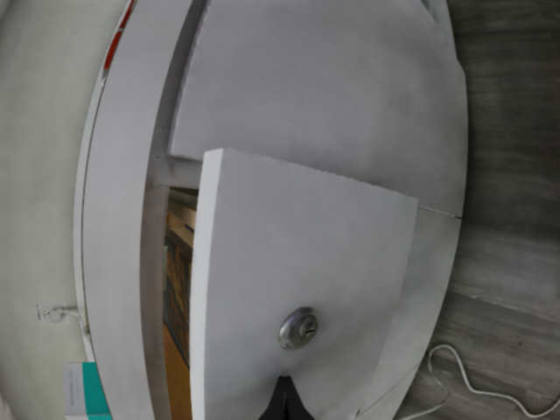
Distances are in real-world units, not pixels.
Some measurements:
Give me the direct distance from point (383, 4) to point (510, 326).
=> 85.6 centimetres
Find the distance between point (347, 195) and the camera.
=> 12.1 centimetres
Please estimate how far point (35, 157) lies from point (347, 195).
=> 77.5 centimetres
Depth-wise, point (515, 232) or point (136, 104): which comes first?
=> Point (136, 104)
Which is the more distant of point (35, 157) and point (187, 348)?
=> Point (35, 157)
